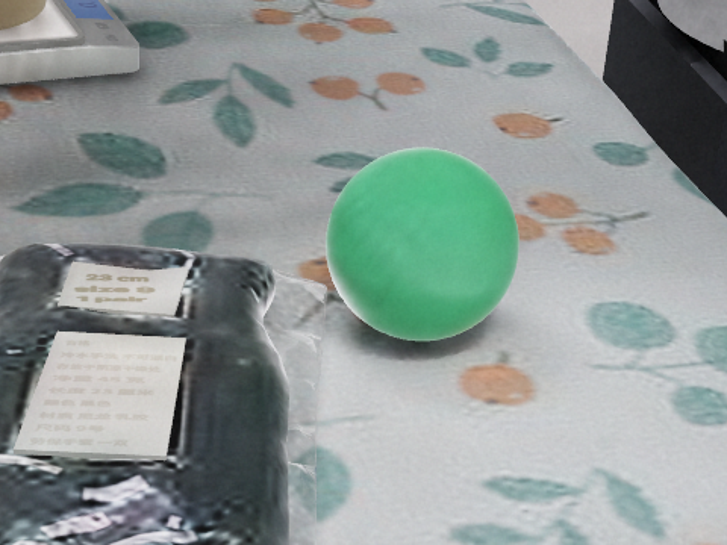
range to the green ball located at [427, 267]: 53.5 centimeters.
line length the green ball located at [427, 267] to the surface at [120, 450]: 11.7 centimeters.
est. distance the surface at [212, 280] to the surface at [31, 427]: 9.7 centimeters.
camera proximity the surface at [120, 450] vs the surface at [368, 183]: The surface at [120, 450].
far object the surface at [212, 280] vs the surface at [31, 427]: The surface at [212, 280].
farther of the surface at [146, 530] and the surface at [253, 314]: The surface at [253, 314].
